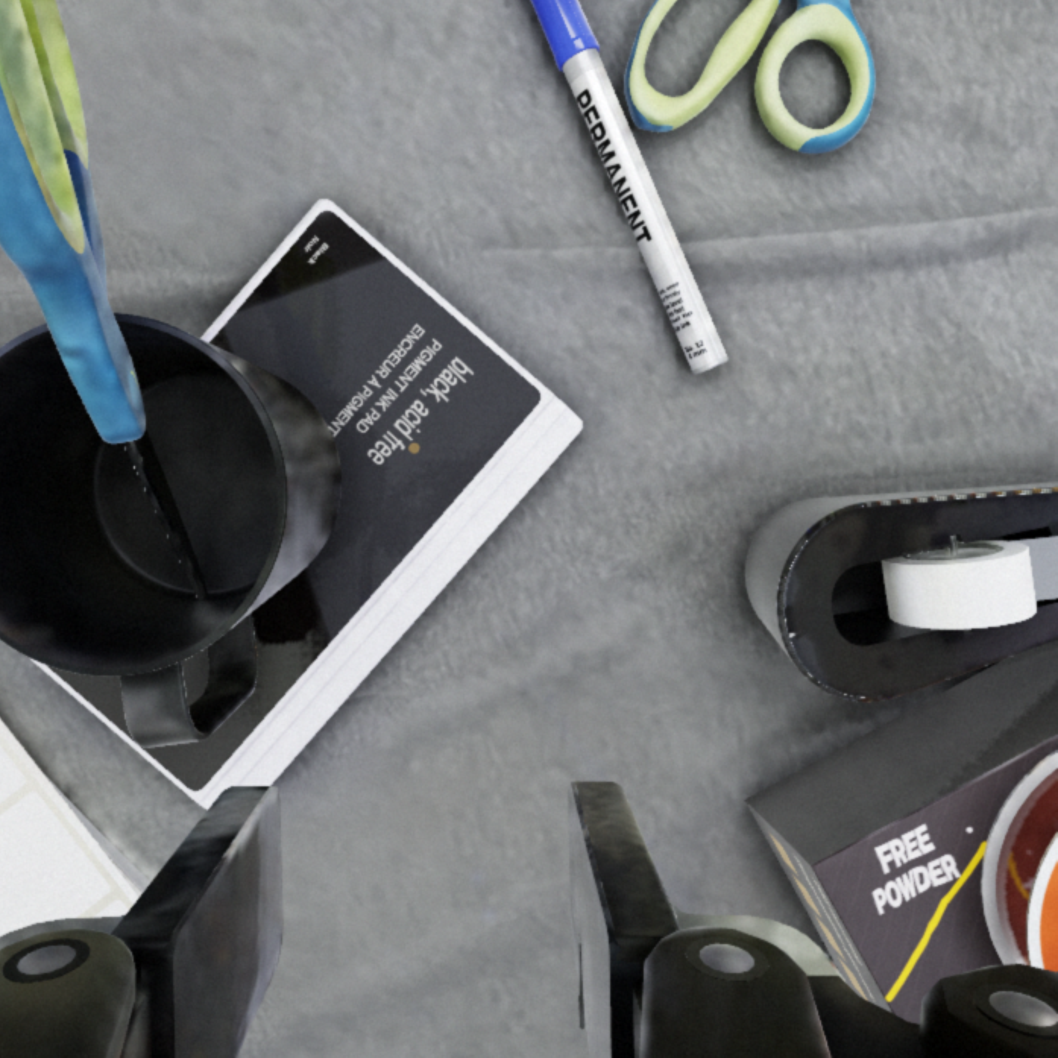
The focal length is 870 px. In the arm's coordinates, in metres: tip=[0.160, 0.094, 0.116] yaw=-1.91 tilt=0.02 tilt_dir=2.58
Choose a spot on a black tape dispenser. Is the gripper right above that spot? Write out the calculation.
Black tape dispenser: at (969, 556)
Going straight down, the gripper lands at: (459, 593)
Gap right in the image ≈ 0.156 m
Gap up in the image ≈ 0.021 m
Image right, in the arm's axes = (cos(yaw), sin(yaw)) = (cos(-1.91), sin(-1.91)) = (-0.333, -0.943)
Image up, in the arm's axes = (-sin(yaw), cos(yaw)) = (0.943, -0.333)
Move = gap right · image right + gap up · image up = 0.156 · (-0.333, -0.943) + 0.021 · (0.943, -0.333) = (-0.032, -0.154) m
New position = tip + move = (0.160, 0.094) + (-0.032, -0.154) = (0.128, -0.060) m
Distance to move = √((-0.032)² + (-0.154)²) = 0.157 m
Lined up (within 0.02 m)? 0.157 ≥ 0.02, so no
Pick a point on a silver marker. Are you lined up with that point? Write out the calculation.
Silver marker: at (645, 213)
Going straight down, the gripper lands at: (459, 593)
Gap right in the image ≈ 0.064 m
Gap up in the image ≈ 0.136 m
Image right, in the arm's axes = (cos(yaw), sin(yaw)) = (cos(-1.91), sin(-1.91)) = (-0.333, -0.943)
Image up, in the arm's axes = (-sin(yaw), cos(yaw)) = (0.943, -0.333)
Move = gap right · image right + gap up · image up = 0.064 · (-0.333, -0.943) + 0.136 · (0.943, -0.333) = (0.107, -0.106) m
New position = tip + move = (0.160, 0.094) + (0.107, -0.106) = (0.267, -0.012) m
Distance to move = √(0.107² + (-0.106)²) = 0.151 m
Lined up (within 0.02 m)? 0.151 ≥ 0.02, so no
